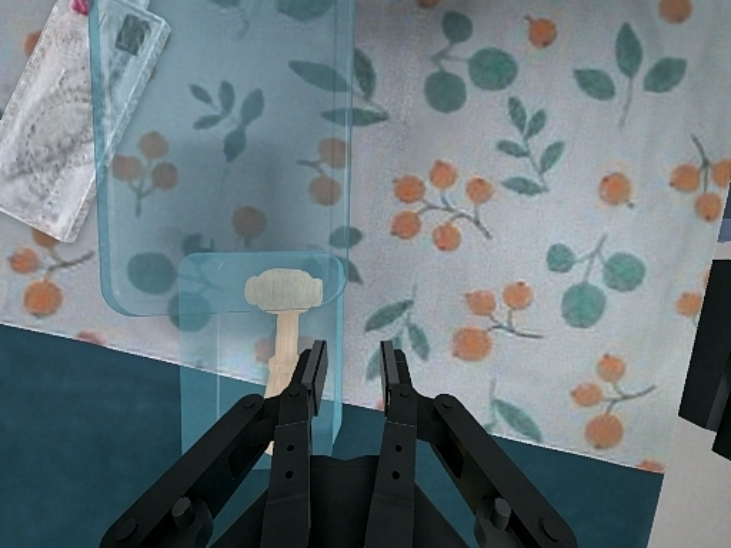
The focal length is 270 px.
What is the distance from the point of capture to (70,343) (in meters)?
0.212

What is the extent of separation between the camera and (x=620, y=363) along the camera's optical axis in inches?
8.34

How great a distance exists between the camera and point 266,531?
7.2 cm

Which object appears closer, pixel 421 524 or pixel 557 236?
pixel 421 524

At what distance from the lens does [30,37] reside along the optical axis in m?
0.203

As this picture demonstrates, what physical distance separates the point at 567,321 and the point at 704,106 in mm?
191

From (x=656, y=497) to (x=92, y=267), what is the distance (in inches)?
18.66

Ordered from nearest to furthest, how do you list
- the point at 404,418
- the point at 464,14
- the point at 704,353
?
1. the point at 404,418
2. the point at 464,14
3. the point at 704,353

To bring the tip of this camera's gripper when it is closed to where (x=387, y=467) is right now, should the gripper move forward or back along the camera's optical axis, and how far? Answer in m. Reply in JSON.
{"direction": "back", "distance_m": 0.075}

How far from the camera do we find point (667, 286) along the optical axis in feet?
0.690

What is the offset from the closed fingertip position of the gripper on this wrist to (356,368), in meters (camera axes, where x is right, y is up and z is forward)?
(0.000, -0.022, 0.047)

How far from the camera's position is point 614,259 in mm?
210

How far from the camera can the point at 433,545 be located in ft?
0.248

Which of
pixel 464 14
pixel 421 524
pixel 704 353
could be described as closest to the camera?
pixel 421 524

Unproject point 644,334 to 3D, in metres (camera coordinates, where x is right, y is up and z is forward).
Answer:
(0.215, -0.047, 0.211)

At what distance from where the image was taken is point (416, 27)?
0.204 m

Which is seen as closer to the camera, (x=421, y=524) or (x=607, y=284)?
(x=421, y=524)

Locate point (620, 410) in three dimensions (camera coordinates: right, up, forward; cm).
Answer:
(19.8, -10.6, 21.3)

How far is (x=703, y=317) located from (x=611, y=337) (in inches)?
4.19

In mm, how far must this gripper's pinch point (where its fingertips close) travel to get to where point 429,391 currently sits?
84

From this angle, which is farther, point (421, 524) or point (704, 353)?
point (704, 353)

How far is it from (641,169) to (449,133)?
149 mm

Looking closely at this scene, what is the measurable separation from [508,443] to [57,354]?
0.358 m

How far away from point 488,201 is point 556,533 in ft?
0.614

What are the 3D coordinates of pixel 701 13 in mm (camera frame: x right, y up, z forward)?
(251, 194, 205)

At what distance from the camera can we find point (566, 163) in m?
0.207

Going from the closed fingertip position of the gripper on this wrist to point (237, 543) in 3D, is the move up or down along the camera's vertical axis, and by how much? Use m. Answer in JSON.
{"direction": "down", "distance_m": 0.024}
